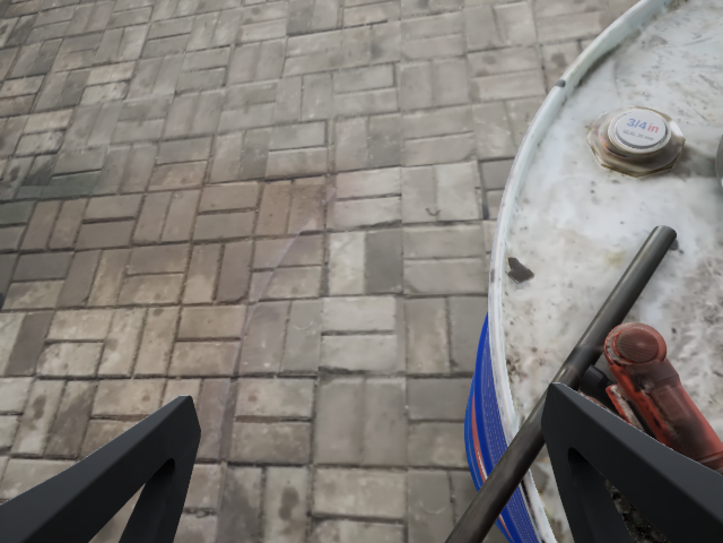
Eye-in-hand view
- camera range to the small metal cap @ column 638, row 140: 26cm
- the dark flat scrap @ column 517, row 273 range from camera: 25cm
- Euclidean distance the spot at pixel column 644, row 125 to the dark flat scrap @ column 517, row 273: 12cm
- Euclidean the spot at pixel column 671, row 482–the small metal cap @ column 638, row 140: 25cm
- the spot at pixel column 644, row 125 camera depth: 27cm
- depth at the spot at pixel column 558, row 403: 10cm
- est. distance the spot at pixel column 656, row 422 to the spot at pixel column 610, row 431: 12cm
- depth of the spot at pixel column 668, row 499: 7cm
